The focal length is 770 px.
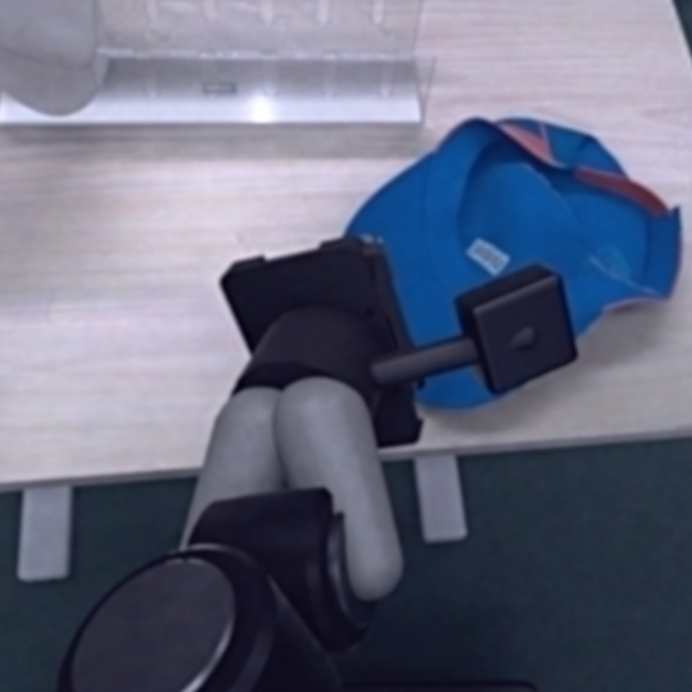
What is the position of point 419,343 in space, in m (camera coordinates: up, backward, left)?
(0.002, -0.482, -0.047)

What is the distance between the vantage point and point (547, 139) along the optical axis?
21.70 inches

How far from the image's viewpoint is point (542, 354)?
309 mm

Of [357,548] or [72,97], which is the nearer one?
[357,548]

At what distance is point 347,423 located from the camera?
10.98 inches

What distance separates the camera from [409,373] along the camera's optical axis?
0.311 metres

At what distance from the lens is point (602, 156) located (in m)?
0.558

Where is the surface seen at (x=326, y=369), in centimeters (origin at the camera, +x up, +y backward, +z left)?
(-0.9, -29.3, 0.7)

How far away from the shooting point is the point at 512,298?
0.297 m

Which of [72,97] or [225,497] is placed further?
[72,97]

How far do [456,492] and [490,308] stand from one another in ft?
2.923

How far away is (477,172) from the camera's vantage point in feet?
1.778

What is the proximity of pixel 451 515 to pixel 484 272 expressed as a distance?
2.275 ft

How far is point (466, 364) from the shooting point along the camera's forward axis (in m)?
0.309

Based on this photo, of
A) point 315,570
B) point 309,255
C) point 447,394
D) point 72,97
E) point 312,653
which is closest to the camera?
point 312,653

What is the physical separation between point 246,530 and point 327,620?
0.040 meters

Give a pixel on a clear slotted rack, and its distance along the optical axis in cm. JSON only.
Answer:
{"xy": [255, 60], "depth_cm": 49.7}

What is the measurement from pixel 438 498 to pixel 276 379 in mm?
887
